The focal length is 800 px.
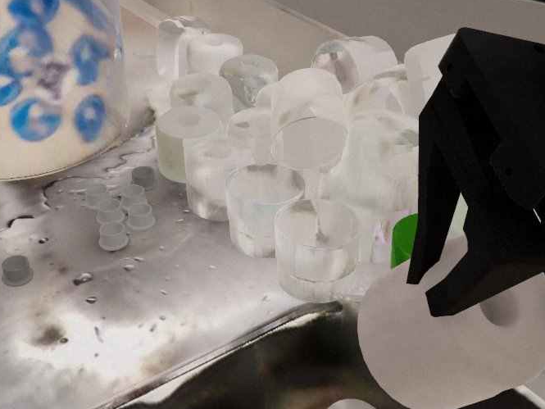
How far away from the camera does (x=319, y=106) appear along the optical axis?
0.609m

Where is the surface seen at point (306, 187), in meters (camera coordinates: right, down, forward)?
(0.027, -0.014, 0.634)

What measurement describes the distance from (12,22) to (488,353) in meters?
0.473

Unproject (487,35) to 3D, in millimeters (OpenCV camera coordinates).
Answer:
(66, -52, 247)

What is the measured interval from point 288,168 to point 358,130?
82 mm

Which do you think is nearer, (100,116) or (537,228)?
(537,228)

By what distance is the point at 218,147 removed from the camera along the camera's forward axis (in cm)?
65.6

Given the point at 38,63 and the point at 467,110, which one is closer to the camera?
the point at 467,110

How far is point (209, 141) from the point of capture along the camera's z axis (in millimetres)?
663

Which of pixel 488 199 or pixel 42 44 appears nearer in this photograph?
pixel 488 199

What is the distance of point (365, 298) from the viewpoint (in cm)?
32.4

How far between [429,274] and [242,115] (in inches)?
17.04

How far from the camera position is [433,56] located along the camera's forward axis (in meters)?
0.570

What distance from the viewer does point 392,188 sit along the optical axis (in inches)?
22.44

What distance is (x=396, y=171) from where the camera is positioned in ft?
1.849

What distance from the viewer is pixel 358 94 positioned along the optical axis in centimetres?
64.5

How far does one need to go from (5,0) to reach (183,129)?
0.174 meters

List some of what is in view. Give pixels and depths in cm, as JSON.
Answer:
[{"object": "clear short cylinder", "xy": [305, 255], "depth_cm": 54.2}]
